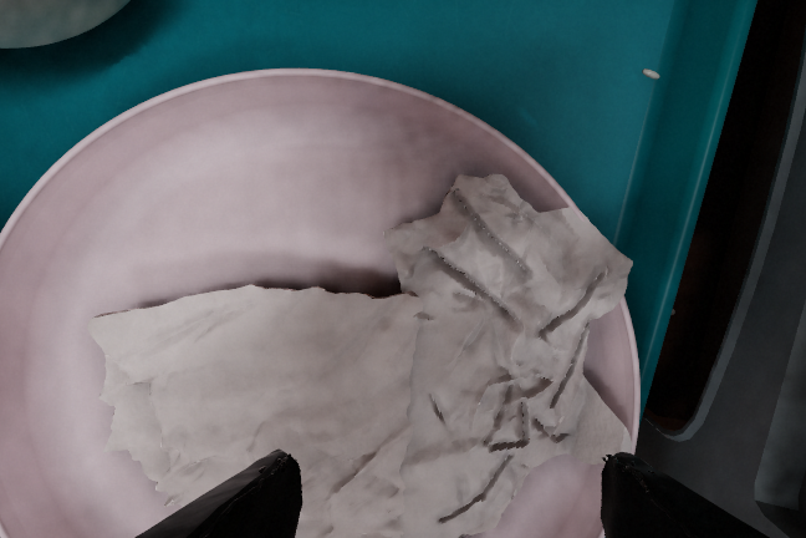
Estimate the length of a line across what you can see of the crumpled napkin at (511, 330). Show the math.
Physical size: about 9.1 cm
Edges: (504, 175), (519, 479)
Size in pixels = sqrt((519 - 504)^2 + (479 - 175)^2) = 304 px
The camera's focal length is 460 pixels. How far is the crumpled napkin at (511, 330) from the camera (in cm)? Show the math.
Distance from the camera = focal length * physical size / size in pixels = 460 * 9.1 / 304 = 13.8 cm
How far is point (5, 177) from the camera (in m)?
0.14
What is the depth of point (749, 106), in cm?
15.0
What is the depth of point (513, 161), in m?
0.13
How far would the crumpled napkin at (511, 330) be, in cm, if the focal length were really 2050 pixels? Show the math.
Distance from the camera = focal length * physical size / size in pixels = 2050 * 9.1 / 304 = 61.4 cm
